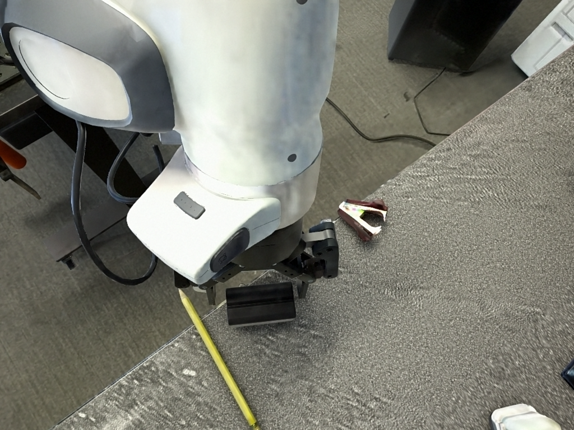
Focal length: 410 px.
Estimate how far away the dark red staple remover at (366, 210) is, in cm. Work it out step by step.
Real size ≈ 4.9 cm
Edges: (351, 226), (380, 198)
Size in pixels = √((380 - 351)² + (226 - 198)²) = 40 px
Distance = focal length × real size / size in pixels = 410 × 4.9 / 40 = 50.2 cm
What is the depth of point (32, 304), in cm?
128.6
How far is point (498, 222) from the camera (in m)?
0.539
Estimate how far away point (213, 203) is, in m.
0.245
